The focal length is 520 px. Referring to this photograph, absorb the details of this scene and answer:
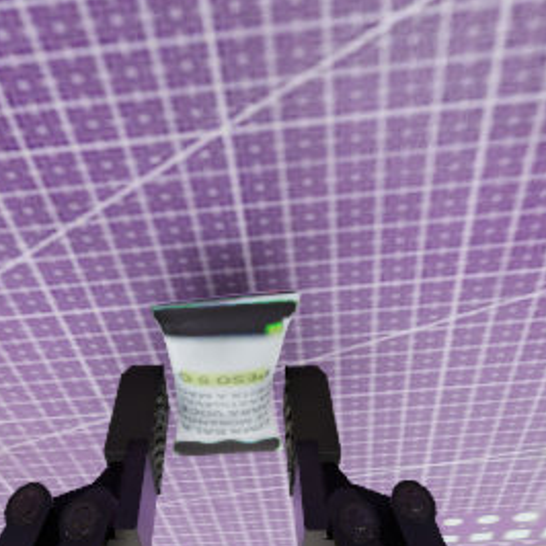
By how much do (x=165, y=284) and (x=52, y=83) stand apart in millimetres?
58

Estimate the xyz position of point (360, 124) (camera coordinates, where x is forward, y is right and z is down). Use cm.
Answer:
(9.7, 1.7, -3.0)

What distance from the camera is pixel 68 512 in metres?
0.099

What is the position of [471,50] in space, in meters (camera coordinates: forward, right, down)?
(0.087, 0.035, -0.040)

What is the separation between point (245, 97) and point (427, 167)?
4.1 centimetres

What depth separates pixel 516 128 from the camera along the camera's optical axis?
0.330 feet

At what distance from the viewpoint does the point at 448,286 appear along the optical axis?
0.448ft

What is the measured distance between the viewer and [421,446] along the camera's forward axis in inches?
7.89

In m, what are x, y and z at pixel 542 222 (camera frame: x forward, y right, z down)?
(0.121, 0.059, -0.014)

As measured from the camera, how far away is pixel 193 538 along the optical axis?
0.840 ft

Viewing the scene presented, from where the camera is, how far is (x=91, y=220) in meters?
0.112

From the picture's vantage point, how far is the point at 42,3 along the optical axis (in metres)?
0.074

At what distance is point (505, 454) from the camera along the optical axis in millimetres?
208

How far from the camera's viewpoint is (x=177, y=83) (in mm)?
87
